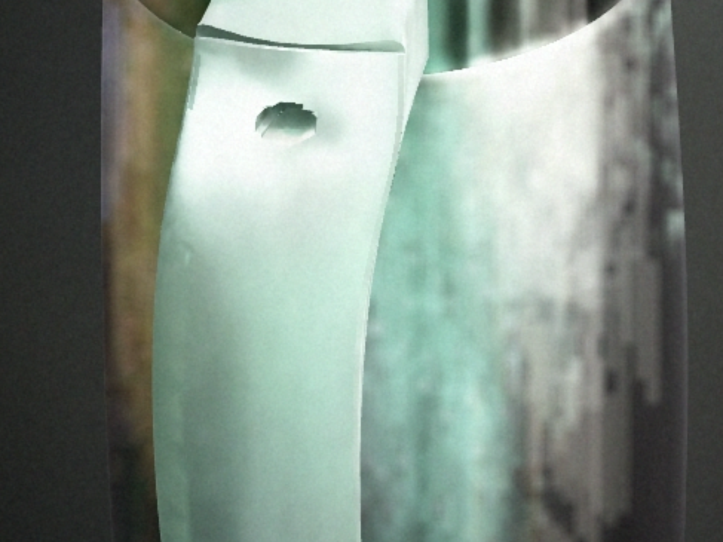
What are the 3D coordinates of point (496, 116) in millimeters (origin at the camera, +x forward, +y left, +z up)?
(421, -18, 20)

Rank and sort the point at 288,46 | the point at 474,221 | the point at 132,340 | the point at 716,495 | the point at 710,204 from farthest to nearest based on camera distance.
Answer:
the point at 710,204 → the point at 716,495 → the point at 132,340 → the point at 474,221 → the point at 288,46

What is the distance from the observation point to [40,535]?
2.074ft

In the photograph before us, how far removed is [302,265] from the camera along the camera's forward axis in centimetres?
39.0

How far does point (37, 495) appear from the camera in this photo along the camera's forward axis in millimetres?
641

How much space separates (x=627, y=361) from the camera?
1.505ft

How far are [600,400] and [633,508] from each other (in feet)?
0.086

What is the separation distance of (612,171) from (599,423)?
42 mm

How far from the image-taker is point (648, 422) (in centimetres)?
47.1

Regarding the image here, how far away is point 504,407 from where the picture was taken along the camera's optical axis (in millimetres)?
448

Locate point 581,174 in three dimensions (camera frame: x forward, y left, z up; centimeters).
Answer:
(43.3, -3.0, 1.3)

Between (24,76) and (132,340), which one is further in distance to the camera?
(24,76)

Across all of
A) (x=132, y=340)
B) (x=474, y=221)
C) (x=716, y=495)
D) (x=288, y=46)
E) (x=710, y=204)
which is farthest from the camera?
(x=710, y=204)

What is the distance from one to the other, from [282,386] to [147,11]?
62mm

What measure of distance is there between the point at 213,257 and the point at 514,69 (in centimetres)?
5.2

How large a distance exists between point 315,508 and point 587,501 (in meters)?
0.074

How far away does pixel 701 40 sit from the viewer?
0.761m

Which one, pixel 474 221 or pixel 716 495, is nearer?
pixel 474 221

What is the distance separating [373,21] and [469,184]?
0.044 m

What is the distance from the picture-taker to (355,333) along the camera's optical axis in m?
0.394

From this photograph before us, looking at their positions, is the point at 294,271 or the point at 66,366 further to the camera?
the point at 66,366

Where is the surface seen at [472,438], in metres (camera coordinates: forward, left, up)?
(0.449, -0.016, -0.024)

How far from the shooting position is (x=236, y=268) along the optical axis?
0.392m
